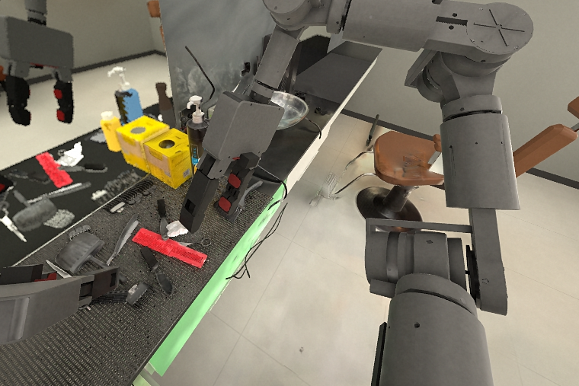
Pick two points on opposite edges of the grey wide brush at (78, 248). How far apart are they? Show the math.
True span: about 8.0 cm
Opposite edges: (76, 235), (83, 267)
Span in the image = sqrt((83 - 76)^2 + (267 - 235)^2) = 33 px
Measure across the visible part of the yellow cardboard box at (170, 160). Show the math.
True span: about 18.5 cm
Opposite edges: (163, 133), (177, 187)
Span in the image = sqrt((177 - 163)^2 + (187 - 133)^2) = 56 px
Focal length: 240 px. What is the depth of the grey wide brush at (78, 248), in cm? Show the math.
Depth = focal length * true span / span in the image = 240 * 8.0 / 33 = 58.2 cm
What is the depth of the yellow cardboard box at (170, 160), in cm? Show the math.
Depth = focal length * true span / span in the image = 240 * 18.5 / 56 = 79.3 cm
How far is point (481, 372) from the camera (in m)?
0.220
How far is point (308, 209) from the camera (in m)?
2.107
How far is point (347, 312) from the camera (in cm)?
149.4
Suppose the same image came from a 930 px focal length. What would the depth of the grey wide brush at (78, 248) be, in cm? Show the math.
Depth = focal length * true span / span in the image = 930 * 8.0 / 33 = 225.5 cm
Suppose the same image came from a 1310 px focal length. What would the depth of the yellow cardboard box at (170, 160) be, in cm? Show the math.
Depth = focal length * true span / span in the image = 1310 * 18.5 / 56 = 432.8 cm
